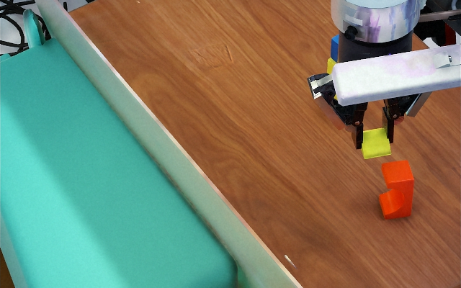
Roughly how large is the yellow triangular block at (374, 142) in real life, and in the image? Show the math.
Actual span ~ 3.0 cm
Endpoints: (361, 145), (388, 140)
Apparent span = sqrt((388 - 361)**2 + (145 - 140)**2) = 27 px
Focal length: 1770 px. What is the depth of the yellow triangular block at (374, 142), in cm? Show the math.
Distance from the camera = focal length * actual span / apparent span = 1770 * 3.0 / 27 = 196.7 cm
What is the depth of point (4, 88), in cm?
202.6
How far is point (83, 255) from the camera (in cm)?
187.9
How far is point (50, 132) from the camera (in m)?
1.987
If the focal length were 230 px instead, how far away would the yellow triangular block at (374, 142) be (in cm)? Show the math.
Distance from the camera = focal length * actual span / apparent span = 230 * 3.0 / 27 = 25.6 cm
